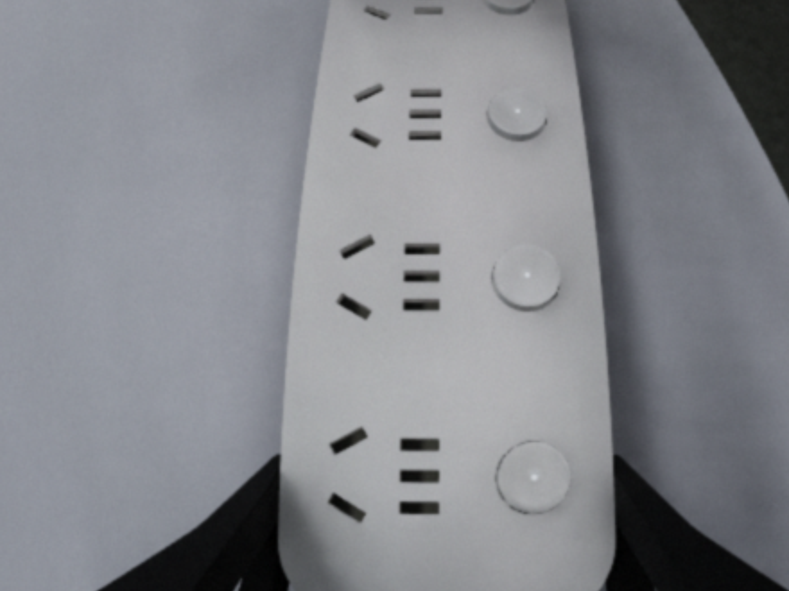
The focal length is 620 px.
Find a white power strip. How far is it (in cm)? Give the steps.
Position in the image: (406, 341)
Endpoints: (294, 275), (600, 275)
Size in pixels = 600 − 294 = 306 px
True size ≈ 6.7 cm
Distance = focal length × true size ÷ size in pixels = 620 × 6.7 ÷ 306 = 13.6 cm
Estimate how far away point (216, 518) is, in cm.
9.3
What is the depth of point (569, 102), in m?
0.149
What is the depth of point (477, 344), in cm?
12.6
